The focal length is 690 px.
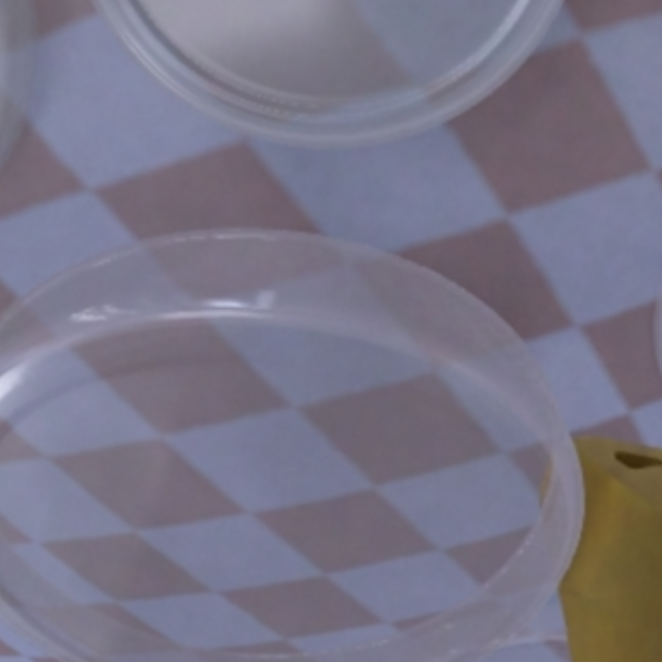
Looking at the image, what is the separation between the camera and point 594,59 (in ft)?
0.381

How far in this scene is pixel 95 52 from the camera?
0.113 metres

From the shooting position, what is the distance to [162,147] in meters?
0.123

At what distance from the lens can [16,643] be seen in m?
0.217

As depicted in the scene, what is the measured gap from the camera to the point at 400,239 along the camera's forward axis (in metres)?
0.135

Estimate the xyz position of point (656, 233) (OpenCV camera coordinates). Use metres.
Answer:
(0.070, -0.018, 0.136)

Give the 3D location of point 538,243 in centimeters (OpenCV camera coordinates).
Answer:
(4.2, -1.7, 13.6)

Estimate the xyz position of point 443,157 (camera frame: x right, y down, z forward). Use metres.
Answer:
(0.021, -0.032, 0.126)

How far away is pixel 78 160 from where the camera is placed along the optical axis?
124 millimetres

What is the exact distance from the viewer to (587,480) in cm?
8.6

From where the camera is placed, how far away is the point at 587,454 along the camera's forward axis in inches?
3.41

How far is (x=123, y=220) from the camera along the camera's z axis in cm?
13.1
